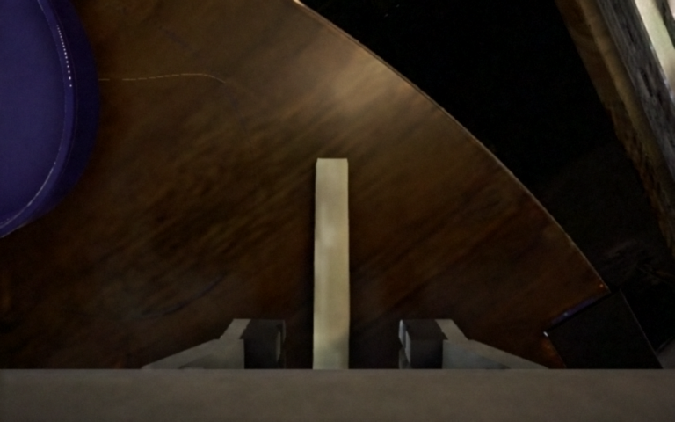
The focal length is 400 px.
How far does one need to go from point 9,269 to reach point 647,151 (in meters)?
0.466

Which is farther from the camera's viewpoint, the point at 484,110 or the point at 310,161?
the point at 484,110

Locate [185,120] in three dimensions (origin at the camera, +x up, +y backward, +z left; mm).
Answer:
(27, -119, 45)

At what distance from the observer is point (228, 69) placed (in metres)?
0.115

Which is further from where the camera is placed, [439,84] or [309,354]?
[439,84]

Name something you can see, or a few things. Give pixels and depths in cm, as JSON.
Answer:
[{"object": "wooden spoon", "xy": [325, 239], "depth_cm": 12.3}]

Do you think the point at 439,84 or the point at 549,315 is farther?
the point at 439,84

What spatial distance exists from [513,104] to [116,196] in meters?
1.229

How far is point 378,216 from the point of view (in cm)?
12.6

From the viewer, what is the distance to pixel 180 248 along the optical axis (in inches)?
5.04

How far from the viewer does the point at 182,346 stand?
0.447ft

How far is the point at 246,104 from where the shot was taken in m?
0.118

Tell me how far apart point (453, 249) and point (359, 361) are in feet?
0.167

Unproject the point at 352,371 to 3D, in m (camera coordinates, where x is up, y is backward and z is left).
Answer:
(-0.027, -0.067, -0.002)

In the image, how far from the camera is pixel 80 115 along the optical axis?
0.348 feet

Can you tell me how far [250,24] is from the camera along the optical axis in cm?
11.3

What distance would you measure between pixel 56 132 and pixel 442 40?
1.048m

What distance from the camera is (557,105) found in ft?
3.825
